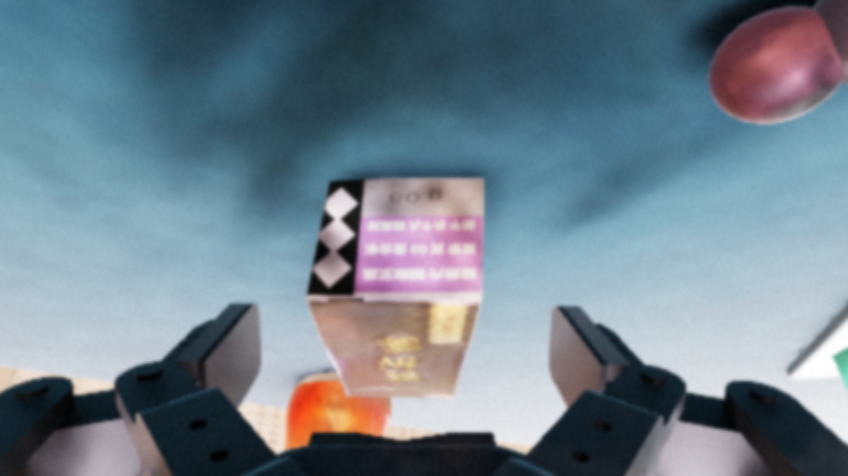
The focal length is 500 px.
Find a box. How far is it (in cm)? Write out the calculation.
Location: (420, 259)
Edge pixels: (308, 288), (481, 288)
Apparent span = 481 - 308 = 173 px
Real span ≈ 4.3 cm
Depth = focal length · real span / apparent span = 500 · 4.3 / 173 = 12.4 cm
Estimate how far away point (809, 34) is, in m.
0.083
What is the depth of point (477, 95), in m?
0.114
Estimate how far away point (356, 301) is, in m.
0.124
